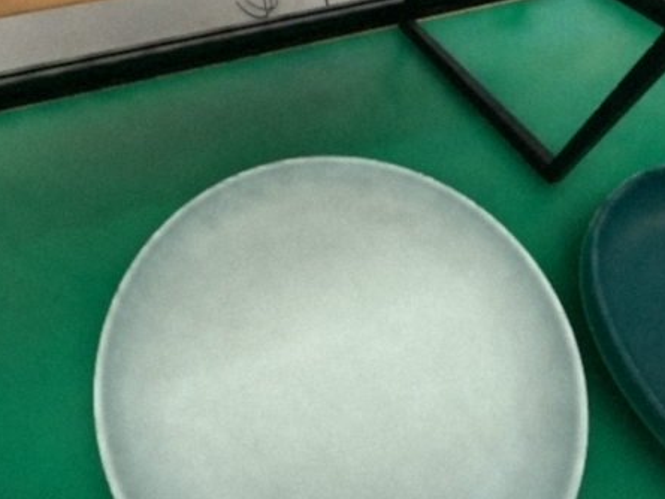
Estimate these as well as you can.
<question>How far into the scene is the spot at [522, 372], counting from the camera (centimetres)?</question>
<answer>15.6 cm</answer>
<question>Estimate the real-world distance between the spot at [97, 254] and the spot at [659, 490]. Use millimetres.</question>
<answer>293 mm</answer>
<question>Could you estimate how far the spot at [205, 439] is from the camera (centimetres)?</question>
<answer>13.6 cm</answer>
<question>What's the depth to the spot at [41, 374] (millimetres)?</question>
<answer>149 mm</answer>
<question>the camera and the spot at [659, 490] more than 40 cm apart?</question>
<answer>no</answer>
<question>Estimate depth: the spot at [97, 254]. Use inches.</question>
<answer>7.3 in</answer>
